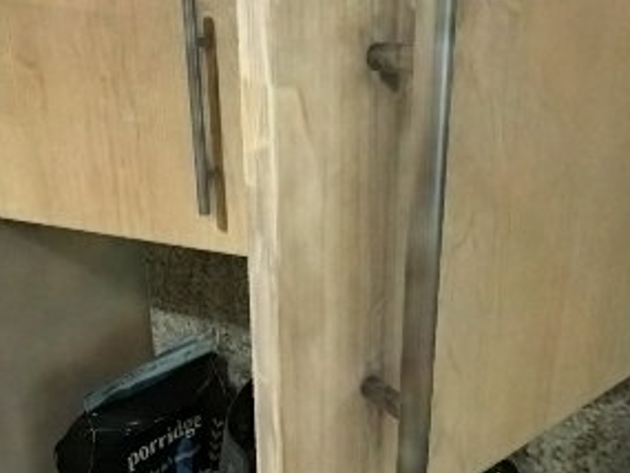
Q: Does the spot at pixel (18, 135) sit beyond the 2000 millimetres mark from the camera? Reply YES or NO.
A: NO
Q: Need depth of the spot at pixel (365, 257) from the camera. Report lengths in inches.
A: It's 9.0 inches away.
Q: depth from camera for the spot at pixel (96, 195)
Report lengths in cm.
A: 69.8 centimetres, roughly.
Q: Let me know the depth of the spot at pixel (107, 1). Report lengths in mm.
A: Estimated at 612 millimetres.
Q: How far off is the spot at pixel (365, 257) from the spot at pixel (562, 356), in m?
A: I'd say 0.180 metres.
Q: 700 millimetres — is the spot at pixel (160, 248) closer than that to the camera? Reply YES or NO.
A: NO
